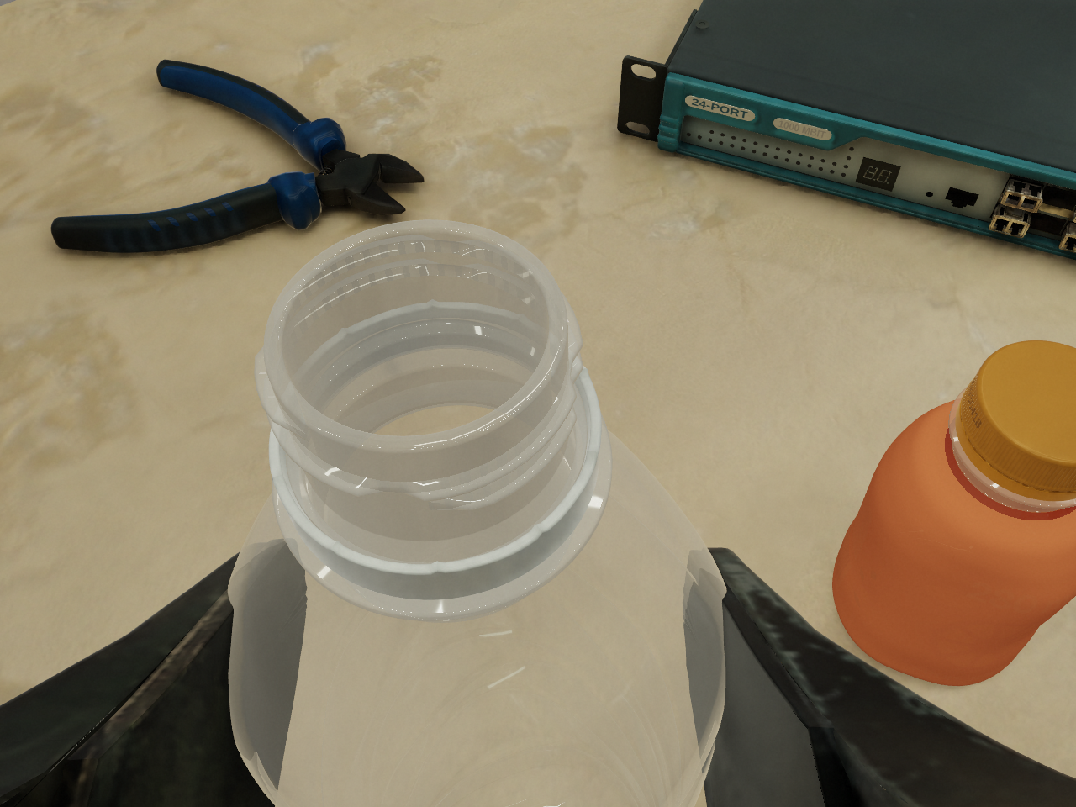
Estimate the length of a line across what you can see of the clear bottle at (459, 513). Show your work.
Actual size ≈ 4.7 cm
Endpoints: (259, 513), (684, 513)
Size in pixels = 684 - 259 = 425 px
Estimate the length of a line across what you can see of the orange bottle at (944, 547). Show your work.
Actual size ≈ 6.3 cm
Endpoints: (871, 477), (1034, 633)
Size in pixels = sqrt((1034 - 871)^2 + (633 - 477)^2) = 226 px
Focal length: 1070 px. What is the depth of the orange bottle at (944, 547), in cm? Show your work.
Distance = focal length * actual size / size in pixels = 1070 * 6.3 / 226 = 29.8 cm
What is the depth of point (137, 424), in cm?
40.2
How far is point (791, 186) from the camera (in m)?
0.48
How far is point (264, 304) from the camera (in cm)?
43.6
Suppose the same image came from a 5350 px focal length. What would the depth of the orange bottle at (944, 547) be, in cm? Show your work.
Distance = focal length * actual size / size in pixels = 5350 * 6.3 / 226 = 149.1 cm
